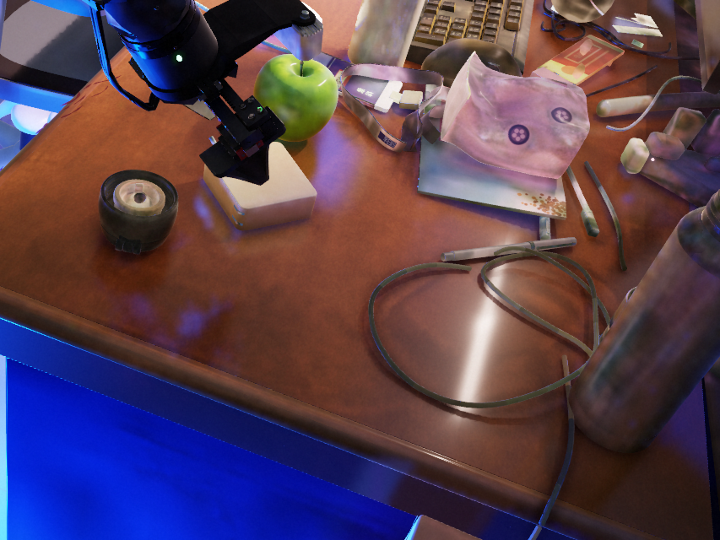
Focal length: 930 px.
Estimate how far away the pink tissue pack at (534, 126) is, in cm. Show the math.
Actual span ≈ 14.6 cm
Edges: (447, 97), (583, 142)
Span in pixels = sqrt((583 - 447)^2 + (142 - 97)^2) = 143 px
Distance from the camera = focal length * actual span / span in pixels = 930 * 14.6 / 143 = 95.0 cm
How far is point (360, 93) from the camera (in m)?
0.992
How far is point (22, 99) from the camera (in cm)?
139.6
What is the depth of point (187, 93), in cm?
65.5
